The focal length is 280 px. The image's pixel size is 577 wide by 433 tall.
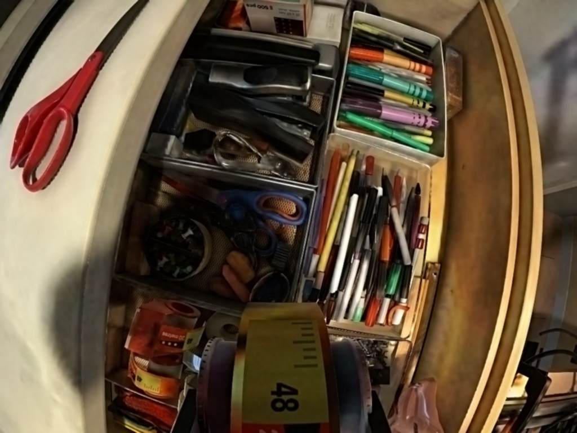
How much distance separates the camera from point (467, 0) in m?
0.28

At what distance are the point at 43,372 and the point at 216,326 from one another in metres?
0.21

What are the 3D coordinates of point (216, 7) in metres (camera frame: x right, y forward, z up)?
(-0.118, 0.347, 0.341)

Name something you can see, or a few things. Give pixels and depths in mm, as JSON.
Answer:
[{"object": "pen", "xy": [379, 286], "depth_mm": 293}, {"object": "black stapler", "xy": [294, 127], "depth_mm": 335}, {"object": "red scissors", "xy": [40, 129], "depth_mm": 136}]

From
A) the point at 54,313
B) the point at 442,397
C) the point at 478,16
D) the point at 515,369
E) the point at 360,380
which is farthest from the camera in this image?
the point at 478,16

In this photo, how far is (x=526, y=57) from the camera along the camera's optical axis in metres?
0.38

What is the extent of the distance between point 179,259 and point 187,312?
0.07m

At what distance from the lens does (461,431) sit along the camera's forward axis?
0.627 ft

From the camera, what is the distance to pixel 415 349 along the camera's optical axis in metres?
0.32

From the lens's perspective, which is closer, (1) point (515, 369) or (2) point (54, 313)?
(2) point (54, 313)

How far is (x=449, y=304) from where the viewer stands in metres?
0.30

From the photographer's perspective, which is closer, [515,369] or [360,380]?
[360,380]

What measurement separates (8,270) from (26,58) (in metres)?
0.22

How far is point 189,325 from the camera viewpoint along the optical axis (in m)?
0.29

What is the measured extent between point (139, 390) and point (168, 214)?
0.809 ft

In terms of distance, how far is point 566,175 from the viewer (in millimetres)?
731

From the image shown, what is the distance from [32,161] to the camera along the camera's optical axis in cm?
13.8

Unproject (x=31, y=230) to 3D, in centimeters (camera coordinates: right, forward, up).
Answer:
(-19.2, 14.2, -1.1)
